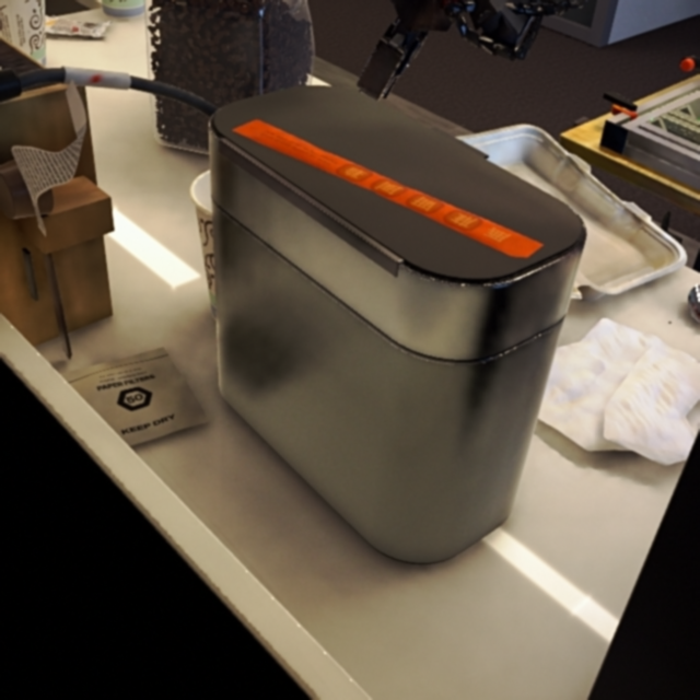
Can you tell how far the steel bin near 316,281 is from the camera? Use mm. Leave out the unit.
Answer: 521
Depth to the spot at pixel 167,616, please. Use mm. Leave out the unit.
Answer: 492
How far into the scene is the orange strip near 347,172, counting from the camera? Use mm. Leave out the unit.
Answer: 521
What's the additional depth of the spot at pixel 587,316 compared with the spot at pixel 677,555? Use mm. Leave out the unit.
Answer: 421
